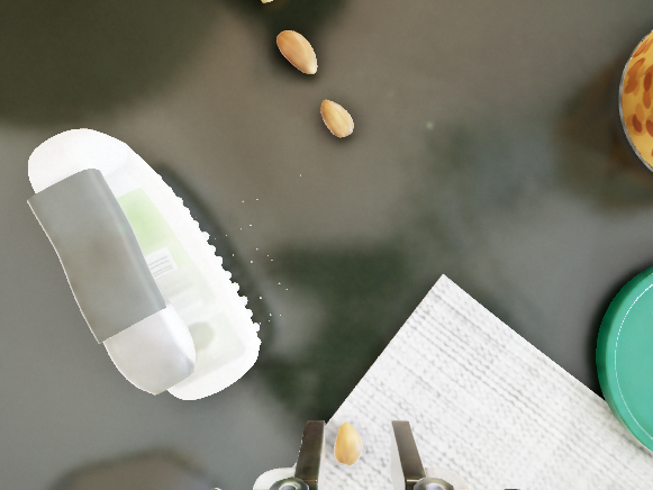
For this photo, is the spot at <90, 245> or the spot at <406, 50> closer to the camera?
The spot at <90, 245>, I think.
Please verify whether the lens is less than 8.8 cm from the nut at <353, 447>.
nope
Let me know the depth of the spot at <369, 32>.
Around 18.4 cm.
Please compute the straight-line distance between the spot at <90, 245> and the nut at <353, 447>.
About 12.4 cm.
Measure the spot at <264, 193> to the spot at <527, 28>, straight line.
About 14.0 cm, straight-line.
